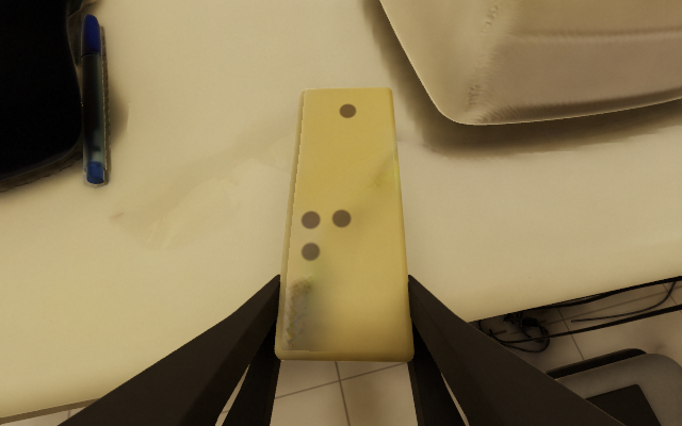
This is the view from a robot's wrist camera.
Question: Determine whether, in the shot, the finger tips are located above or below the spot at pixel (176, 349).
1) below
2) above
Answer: 2

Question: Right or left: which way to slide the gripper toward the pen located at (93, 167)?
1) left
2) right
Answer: 1

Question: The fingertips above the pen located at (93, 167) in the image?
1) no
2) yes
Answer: 1

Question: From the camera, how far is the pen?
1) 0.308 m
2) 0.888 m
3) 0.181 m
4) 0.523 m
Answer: 3

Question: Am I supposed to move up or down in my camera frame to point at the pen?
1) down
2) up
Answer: 2

